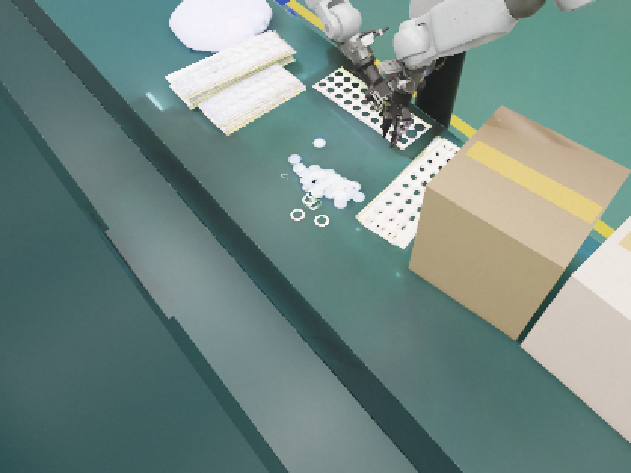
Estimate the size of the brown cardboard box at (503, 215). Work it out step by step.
Physical span ≈ 39.9 cm
Endpoints: (449, 296), (558, 134)
Span in pixels = √((558 - 449)² + (296 - 134)²) = 195 px
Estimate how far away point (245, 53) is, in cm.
157.2
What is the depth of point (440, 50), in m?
1.065
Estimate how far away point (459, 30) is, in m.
1.014
